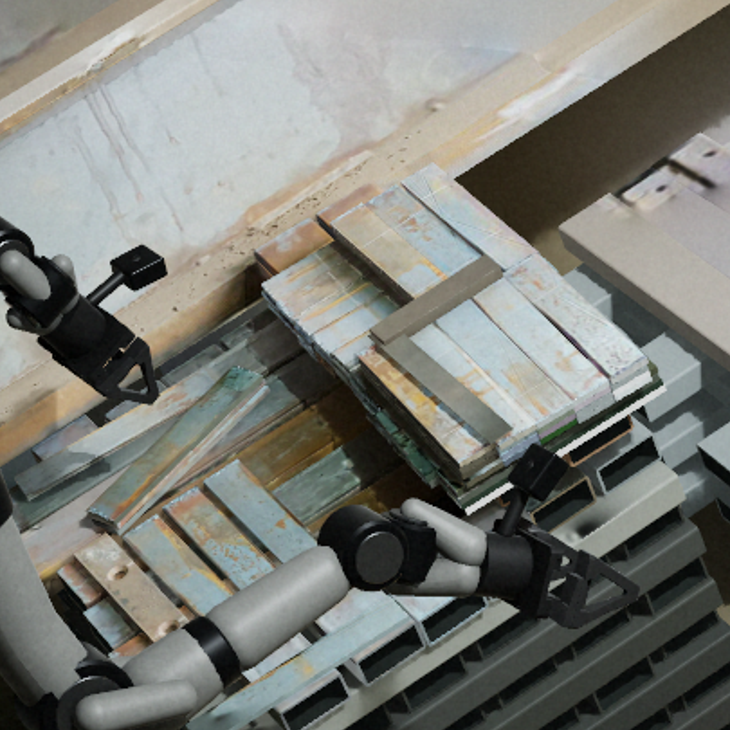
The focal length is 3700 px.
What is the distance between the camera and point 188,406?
3.843 meters

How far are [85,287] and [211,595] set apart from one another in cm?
48.8

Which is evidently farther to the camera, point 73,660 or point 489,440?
point 489,440

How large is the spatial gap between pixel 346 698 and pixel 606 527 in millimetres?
311

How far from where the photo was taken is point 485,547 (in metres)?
3.210

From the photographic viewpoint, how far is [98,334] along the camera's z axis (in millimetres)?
3636

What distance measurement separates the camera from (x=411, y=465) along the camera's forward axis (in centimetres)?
356.4

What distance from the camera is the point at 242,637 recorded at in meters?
3.113

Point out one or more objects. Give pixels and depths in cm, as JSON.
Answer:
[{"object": "rectangular metal tube", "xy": [377, 666], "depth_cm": 356.3}]

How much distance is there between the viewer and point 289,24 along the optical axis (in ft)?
12.874

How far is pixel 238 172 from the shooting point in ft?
13.047

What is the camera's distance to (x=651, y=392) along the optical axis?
3.557 meters

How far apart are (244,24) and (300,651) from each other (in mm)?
720

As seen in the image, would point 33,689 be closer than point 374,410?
Yes

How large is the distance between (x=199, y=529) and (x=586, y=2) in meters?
0.815

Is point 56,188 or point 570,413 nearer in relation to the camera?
point 570,413

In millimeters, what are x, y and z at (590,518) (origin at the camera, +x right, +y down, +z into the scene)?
(221, 151, 3631)

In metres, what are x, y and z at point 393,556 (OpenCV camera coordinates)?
(0.025, 0.163, 3.157)
